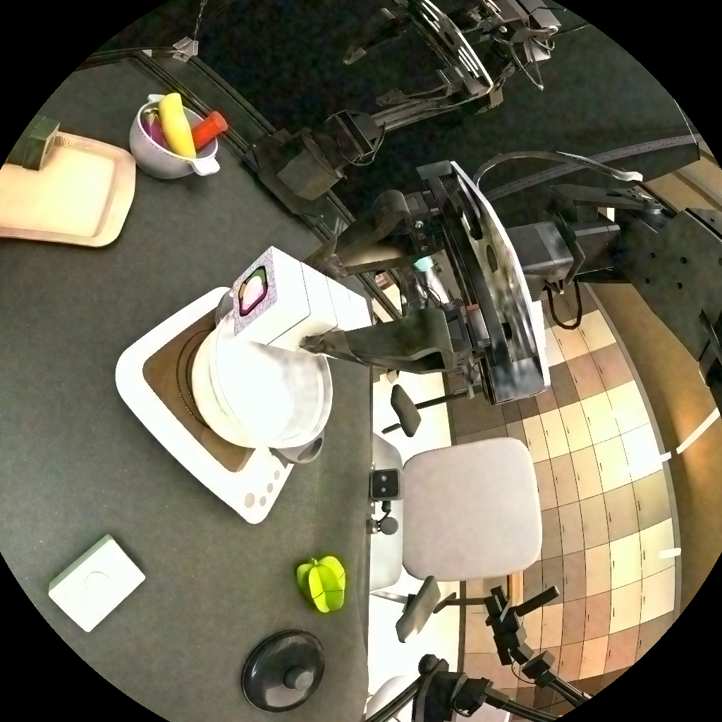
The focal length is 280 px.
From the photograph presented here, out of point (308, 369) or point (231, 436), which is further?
point (308, 369)

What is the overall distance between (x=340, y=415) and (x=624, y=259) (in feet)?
1.220

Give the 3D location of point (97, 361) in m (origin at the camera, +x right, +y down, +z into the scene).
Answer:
(-0.200, 0.000, 0.147)

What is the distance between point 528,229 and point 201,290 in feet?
0.948

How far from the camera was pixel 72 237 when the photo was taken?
12.5 cm

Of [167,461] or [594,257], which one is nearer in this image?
[594,257]

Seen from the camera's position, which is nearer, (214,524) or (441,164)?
(441,164)

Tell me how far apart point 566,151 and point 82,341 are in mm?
962

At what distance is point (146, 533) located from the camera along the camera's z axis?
137mm

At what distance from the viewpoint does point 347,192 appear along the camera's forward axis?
651mm

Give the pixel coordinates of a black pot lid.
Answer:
(291, 658)

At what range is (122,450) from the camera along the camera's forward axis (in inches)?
5.79

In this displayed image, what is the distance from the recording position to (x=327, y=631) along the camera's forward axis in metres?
0.221

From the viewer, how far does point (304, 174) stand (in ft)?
1.288

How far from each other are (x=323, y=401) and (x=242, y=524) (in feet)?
0.461

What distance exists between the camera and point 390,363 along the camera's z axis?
0.152m

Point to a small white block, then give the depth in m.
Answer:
[126, 575], 0.098 m

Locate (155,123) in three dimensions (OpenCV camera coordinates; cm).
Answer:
(-22.6, -26.0, 16.9)

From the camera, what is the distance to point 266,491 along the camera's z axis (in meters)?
0.220
